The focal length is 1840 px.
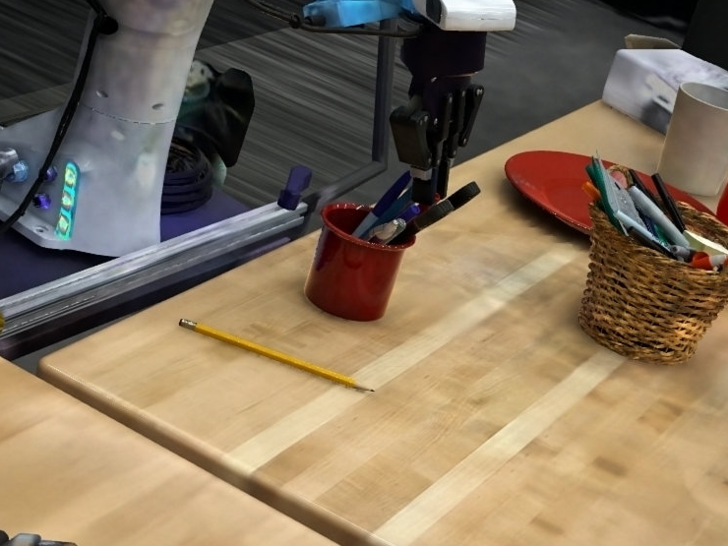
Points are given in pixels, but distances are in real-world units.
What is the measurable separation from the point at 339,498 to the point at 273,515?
70 millimetres

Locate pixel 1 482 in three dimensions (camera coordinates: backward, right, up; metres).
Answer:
(-1.271, -0.252, -0.146)

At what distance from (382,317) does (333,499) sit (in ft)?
1.130

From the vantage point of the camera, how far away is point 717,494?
5.130 feet

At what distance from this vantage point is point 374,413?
1.524m

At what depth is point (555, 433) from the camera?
1584mm

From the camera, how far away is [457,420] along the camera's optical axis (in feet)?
5.100

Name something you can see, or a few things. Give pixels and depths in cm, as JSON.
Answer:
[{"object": "brown wicker basket", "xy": [644, 312], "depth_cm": 175.2}, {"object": "white cup", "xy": [709, 134], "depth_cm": 225.8}, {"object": "red mug", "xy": [349, 279], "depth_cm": 165.7}]

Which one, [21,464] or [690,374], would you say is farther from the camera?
[690,374]

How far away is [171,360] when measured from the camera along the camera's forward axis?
1.510 meters

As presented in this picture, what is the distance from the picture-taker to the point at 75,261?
1841mm

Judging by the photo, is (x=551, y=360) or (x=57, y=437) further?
(x=551, y=360)

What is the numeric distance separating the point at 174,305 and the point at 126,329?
3.03 inches

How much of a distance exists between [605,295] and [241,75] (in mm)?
565

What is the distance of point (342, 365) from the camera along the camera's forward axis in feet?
5.214

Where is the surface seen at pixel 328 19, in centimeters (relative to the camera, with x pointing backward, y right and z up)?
(-155.7, -3.0, 21.5)

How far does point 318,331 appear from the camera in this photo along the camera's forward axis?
5.376 feet

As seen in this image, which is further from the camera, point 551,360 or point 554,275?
point 554,275
